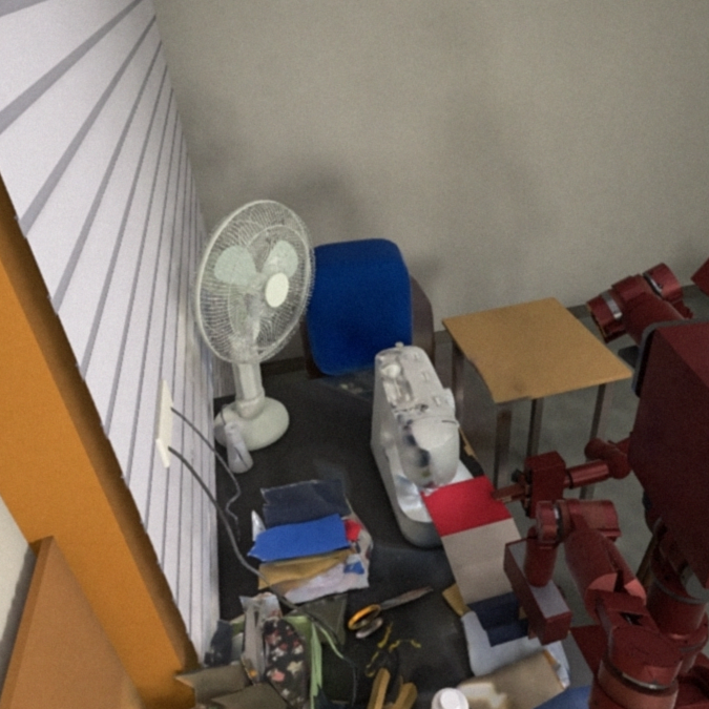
Measured from the camera, the white table fan near [220, 268] is 1.350 meters away.
The depth of point [702, 575] is 0.955 meters.
Of point [35, 398] and the light green box near [297, 623], the more distant from the viewpoint is the light green box near [297, 623].
The depth at the bright blue cloth near [284, 547] is 1.185 meters.
How much farther point [259, 294] is than point [604, 539] from the camera: 0.690 meters.
A string stretched from the light green box near [297, 623] to the bright blue cloth near [284, 547] would measure 0.137 meters.
